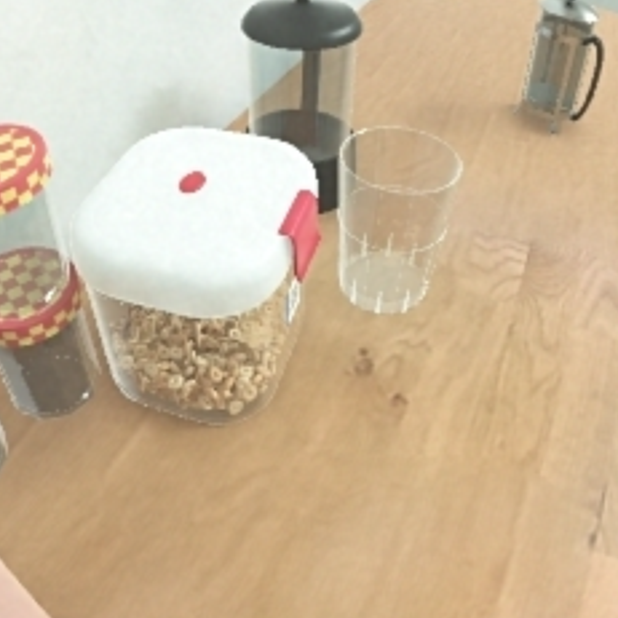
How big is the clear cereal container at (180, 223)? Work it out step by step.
True size ≈ 19.2 cm
Edge pixels: (156, 409), (217, 131)
Size in the image = √((217 − 156)² + (409 − 131)²) = 285 px
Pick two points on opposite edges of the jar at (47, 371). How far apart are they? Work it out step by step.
True size ≈ 6.6 cm
Edge pixels: (6, 387), (95, 354)
Size in the image = √((95 − 6)² + (387 − 354)²) = 95 px
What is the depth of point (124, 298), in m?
0.371
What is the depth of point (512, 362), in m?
0.478
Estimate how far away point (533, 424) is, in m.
0.436
